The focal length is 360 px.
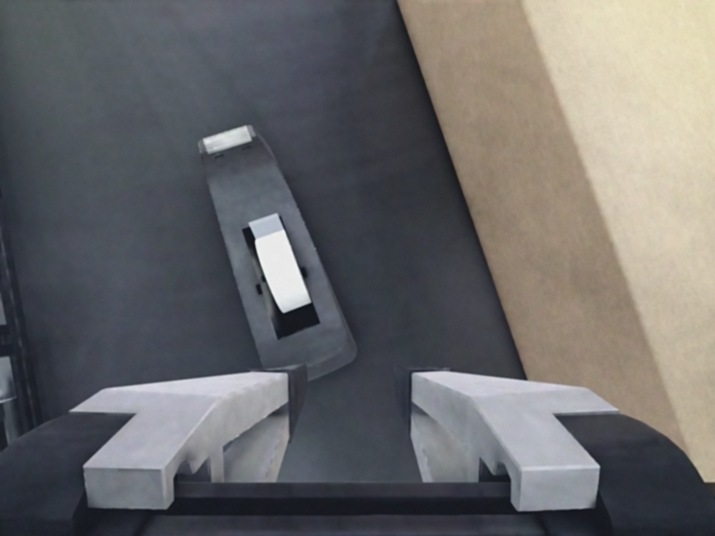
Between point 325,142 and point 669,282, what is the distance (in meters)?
0.235

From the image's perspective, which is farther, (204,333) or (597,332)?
(204,333)

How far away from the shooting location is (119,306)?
25.9 centimetres

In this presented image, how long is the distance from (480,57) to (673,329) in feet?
0.588

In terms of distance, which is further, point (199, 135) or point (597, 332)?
point (199, 135)

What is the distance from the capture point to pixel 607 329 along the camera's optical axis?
184 millimetres

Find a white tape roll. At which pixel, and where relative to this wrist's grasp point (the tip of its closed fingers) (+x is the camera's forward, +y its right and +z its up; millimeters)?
[271,234], offset (91, -52, 63)

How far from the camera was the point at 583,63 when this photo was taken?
0.574 ft

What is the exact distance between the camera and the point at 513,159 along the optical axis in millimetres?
218

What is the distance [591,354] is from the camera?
201 millimetres

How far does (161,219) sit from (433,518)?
27.8 centimetres

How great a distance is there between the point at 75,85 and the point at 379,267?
270mm

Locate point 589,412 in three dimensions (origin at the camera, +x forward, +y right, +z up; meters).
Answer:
(0.061, 0.039, -0.025)

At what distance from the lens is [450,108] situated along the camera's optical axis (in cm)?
27.3

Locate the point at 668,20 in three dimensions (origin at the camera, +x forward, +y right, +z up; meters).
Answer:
(0.183, 0.158, 0.126)

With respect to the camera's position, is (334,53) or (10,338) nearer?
(10,338)

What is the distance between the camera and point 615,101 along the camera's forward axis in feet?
0.572

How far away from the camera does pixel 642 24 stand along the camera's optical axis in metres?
0.181
